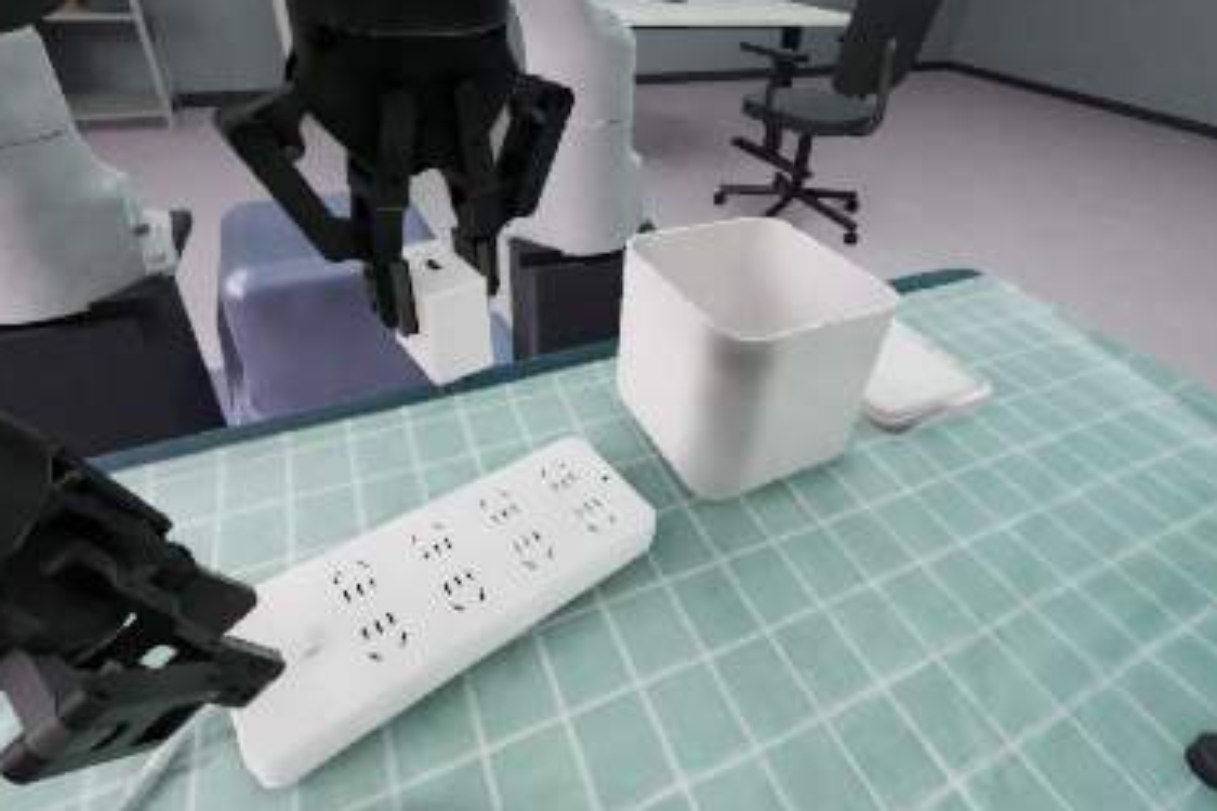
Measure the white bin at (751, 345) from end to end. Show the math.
Physical size ~ 17.8 cm
Edges: (620, 350), (872, 367)
Size in pixels = sqrt((872 - 620)**2 + (367 - 350)**2) = 253 px
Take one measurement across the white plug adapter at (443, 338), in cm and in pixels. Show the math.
Physical size ~ 7.2 cm
Edges: (436, 240), (447, 394)
Size in pixels = sqrt((447 - 436)**2 + (394 - 240)**2) = 154 px
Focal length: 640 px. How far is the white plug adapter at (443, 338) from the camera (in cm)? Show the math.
Distance = focal length * physical size / size in pixels = 640 * 7.2 / 154 = 29.9 cm
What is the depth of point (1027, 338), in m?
0.637
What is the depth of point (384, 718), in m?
0.299
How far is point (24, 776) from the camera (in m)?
0.169
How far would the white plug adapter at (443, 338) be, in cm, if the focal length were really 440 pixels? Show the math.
Distance = focal length * physical size / size in pixels = 440 * 7.2 / 154 = 20.6 cm
